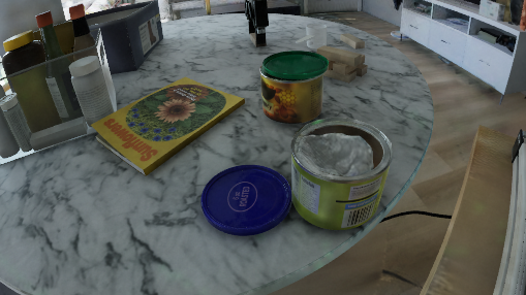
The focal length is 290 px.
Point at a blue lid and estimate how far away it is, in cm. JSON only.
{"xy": [240, 193], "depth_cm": 26.6}
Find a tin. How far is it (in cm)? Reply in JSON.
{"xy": [301, 97], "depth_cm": 35.2}
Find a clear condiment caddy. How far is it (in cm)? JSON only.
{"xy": [34, 110], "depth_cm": 31.0}
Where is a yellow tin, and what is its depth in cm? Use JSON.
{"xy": [340, 193], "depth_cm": 20.1}
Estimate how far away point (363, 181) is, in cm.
19.3
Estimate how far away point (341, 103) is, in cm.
41.3
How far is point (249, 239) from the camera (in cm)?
22.4
